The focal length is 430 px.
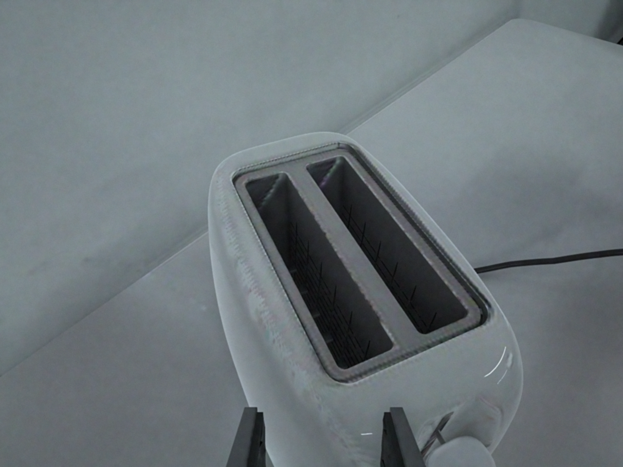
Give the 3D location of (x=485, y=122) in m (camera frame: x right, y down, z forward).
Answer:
(0.242, -0.154, 0.600)

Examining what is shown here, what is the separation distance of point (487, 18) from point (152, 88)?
0.679m

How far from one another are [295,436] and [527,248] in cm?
34.7

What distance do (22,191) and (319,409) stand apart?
260 mm

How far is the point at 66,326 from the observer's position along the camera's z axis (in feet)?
1.284

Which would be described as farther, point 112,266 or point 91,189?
point 112,266

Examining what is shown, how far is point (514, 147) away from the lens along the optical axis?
0.563 m

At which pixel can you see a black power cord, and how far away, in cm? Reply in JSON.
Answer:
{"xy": [599, 254], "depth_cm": 36.3}

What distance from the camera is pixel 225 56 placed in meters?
0.376

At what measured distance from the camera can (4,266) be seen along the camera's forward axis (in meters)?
0.319

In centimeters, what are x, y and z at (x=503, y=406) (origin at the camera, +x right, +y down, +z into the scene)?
(8.3, 7.5, 18.7)

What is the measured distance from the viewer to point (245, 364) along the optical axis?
0.251 m

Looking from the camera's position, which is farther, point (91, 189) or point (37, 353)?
point (37, 353)

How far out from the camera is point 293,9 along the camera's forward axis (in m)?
0.409

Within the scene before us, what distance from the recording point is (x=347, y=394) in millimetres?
178

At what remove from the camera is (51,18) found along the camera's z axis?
0.861ft

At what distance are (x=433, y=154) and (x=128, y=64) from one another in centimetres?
37.7

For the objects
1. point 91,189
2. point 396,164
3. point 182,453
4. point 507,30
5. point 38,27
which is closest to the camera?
point 38,27
